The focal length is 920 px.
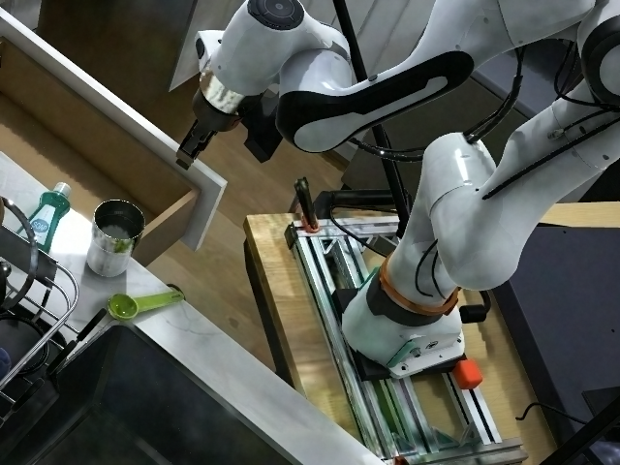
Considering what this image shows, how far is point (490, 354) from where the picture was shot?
5.476ft

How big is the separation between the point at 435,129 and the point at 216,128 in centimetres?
136.9

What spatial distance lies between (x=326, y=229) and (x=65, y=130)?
1.660 feet

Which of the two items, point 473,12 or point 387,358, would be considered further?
point 387,358

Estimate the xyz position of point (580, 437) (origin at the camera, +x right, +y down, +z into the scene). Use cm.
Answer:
(42.7, 32.3, 144.4)

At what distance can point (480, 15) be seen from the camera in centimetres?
108.9

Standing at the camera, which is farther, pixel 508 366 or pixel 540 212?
pixel 508 366

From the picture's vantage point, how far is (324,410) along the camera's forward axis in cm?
148.2

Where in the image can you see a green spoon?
[116,306]

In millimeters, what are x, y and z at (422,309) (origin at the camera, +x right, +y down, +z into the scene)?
(172, 118, 1399)

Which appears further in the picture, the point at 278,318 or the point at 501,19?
the point at 278,318

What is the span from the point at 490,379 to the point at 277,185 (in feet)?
4.397

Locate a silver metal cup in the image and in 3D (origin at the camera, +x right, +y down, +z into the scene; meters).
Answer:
(107,236), at (-0.264, 0.006, 1.190)

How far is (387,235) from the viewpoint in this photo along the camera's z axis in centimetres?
172.3

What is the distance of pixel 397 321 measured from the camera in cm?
143.7

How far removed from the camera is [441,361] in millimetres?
1548

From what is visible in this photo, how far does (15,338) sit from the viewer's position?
42.48 inches

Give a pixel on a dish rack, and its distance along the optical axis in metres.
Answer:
(38, 396), 1.119 metres

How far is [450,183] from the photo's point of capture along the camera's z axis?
4.205 ft

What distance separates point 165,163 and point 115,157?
0.355 ft
